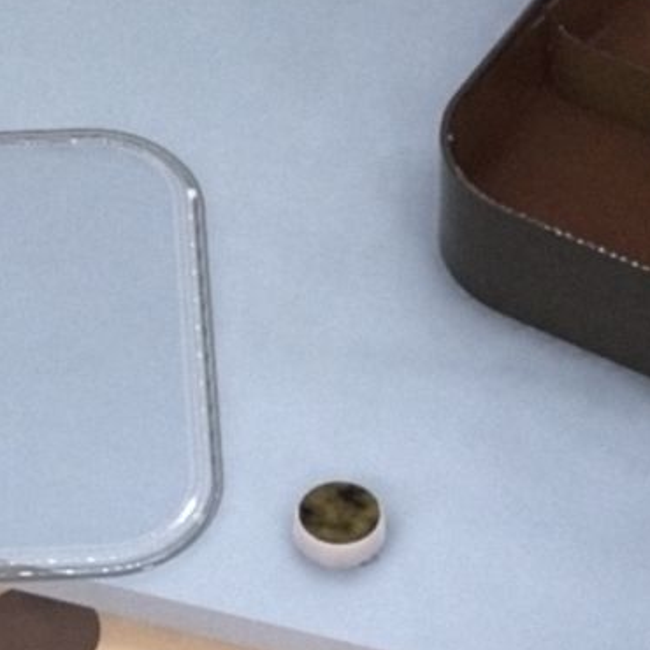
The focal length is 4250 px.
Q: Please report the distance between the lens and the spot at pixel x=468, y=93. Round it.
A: 179 centimetres
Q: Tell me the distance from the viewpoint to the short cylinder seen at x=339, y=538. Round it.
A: 168 centimetres
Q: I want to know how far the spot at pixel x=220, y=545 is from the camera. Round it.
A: 170 centimetres
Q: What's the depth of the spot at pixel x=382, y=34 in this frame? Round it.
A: 191 centimetres
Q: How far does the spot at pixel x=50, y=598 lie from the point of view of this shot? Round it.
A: 170 centimetres
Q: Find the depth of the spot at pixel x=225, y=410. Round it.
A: 175 centimetres
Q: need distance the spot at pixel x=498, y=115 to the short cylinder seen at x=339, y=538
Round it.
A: 24 centimetres
